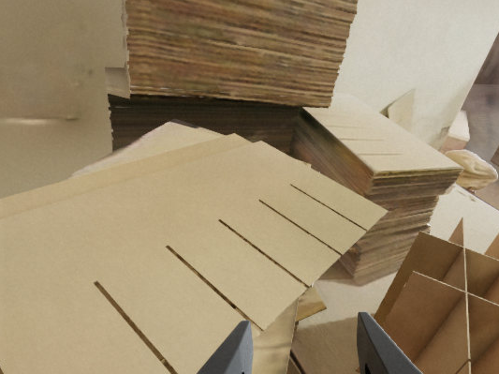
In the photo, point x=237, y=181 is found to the left of the gripper.
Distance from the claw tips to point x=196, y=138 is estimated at 35.5 centimeters.
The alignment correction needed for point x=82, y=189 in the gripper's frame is 19.7 centimeters left and 2.5 centimeters down.
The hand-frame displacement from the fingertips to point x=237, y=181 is 7.2 centimeters left, 4.1 centimeters down and 24.2 centimeters forward.
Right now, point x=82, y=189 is 26.8 centimeters from the gripper tips.
